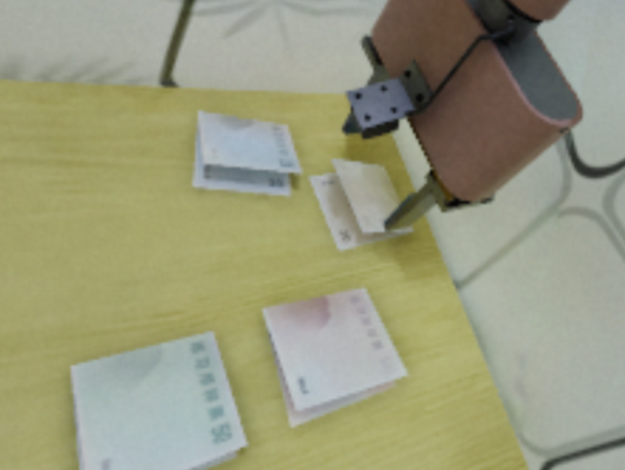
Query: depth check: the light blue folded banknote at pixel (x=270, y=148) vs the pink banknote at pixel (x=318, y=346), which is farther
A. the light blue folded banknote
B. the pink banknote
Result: A.
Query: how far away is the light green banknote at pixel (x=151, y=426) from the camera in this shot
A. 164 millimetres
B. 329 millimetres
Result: B.
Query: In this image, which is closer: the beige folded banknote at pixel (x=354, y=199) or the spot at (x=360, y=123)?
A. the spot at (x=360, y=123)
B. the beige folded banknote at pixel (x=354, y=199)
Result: A.
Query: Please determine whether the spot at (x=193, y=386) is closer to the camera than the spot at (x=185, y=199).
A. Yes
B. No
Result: A.
